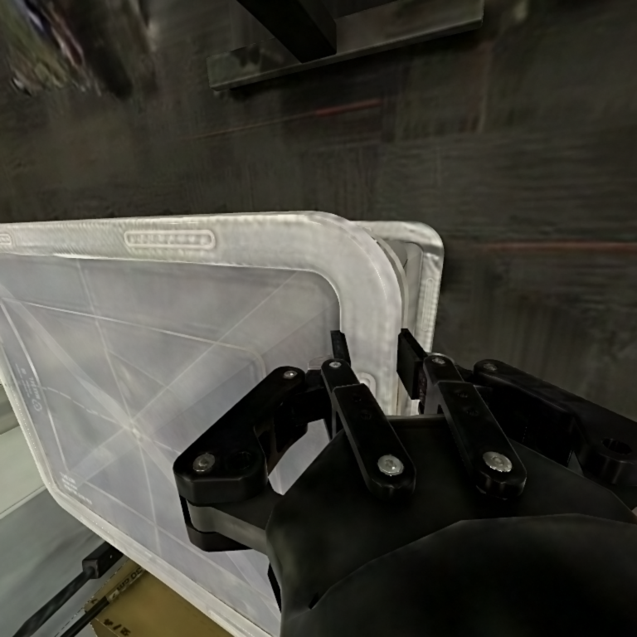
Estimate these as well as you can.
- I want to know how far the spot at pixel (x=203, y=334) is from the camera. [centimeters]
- It's 22.6 cm away.
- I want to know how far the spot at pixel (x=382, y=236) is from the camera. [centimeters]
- 48.4 cm, roughly.
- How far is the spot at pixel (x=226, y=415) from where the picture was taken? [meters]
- Roughly 0.098 m from the viewpoint.
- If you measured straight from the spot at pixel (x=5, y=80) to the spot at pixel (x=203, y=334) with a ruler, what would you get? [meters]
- 1.693 m
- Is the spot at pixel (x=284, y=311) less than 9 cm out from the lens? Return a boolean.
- False
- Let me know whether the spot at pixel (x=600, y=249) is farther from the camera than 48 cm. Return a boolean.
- True
